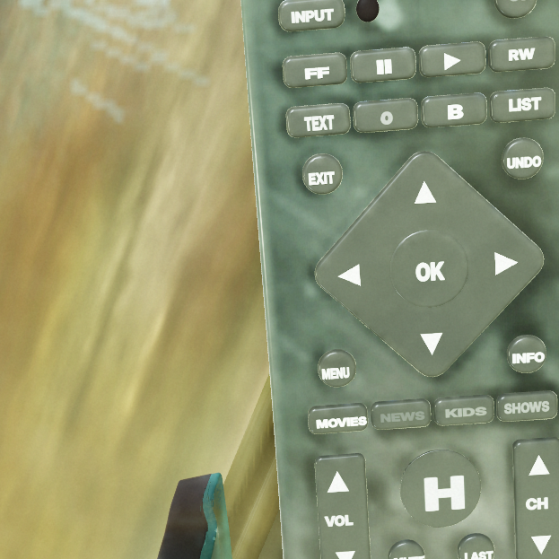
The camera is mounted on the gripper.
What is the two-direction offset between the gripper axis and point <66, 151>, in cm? 8.7cm left; 4.6cm up
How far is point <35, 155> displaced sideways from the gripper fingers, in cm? 9.7cm left
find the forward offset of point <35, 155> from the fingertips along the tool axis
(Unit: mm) 98mm
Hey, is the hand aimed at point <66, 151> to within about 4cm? no
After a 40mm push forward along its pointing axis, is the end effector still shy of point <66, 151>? yes
